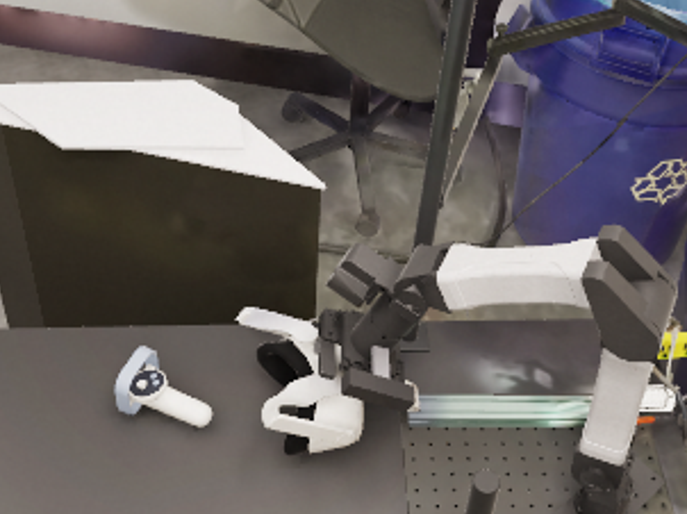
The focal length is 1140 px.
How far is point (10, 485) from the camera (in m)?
1.526
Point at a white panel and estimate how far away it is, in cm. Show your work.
Position in the image: (110, 110)
Edge pixels: (13, 114), (238, 114)
Apparent size = 238 - 13 = 225 px
Real size ≈ 41.9 cm
Distance from the camera = focal length * real size / apparent size = 1140 * 41.9 / 225 = 212.3 cm
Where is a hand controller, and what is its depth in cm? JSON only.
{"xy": [189, 410], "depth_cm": 158.1}
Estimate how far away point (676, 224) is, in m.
2.824
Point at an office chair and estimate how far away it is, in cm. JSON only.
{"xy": [408, 42], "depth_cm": 278.8}
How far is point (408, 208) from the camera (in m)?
3.076
